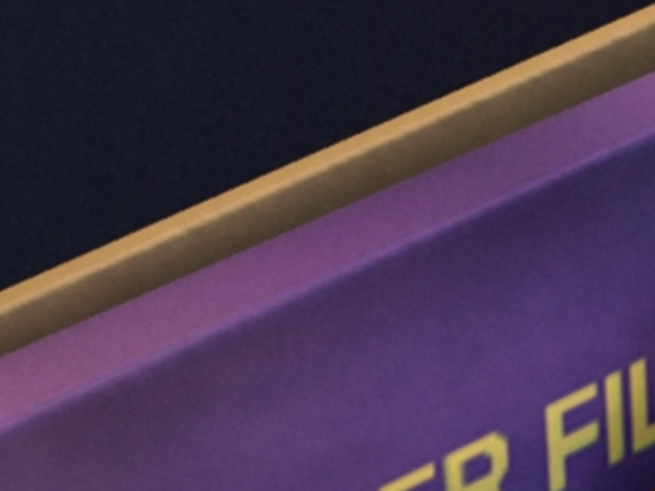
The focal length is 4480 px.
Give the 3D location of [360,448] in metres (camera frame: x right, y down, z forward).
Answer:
(0.004, 0.027, 0.604)

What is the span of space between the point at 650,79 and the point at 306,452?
0.086m

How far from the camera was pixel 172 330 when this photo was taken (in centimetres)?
57.9

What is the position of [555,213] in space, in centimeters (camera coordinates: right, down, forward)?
(3.1, -0.4, 61.8)

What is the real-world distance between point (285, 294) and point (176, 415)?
23mm

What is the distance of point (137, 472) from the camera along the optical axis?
576 mm

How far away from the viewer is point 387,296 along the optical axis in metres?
0.600

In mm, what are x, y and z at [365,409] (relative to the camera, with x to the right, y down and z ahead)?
(5, 22, 603)

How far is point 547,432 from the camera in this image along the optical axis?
630mm

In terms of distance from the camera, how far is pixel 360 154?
0.616 meters

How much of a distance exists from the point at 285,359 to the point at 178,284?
17mm

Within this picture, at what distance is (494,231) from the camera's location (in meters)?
0.611

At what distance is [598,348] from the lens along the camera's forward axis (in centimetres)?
63.2

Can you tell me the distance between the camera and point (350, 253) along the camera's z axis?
59.7 centimetres

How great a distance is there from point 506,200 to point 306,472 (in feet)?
0.155

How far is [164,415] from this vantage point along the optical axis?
1.893ft
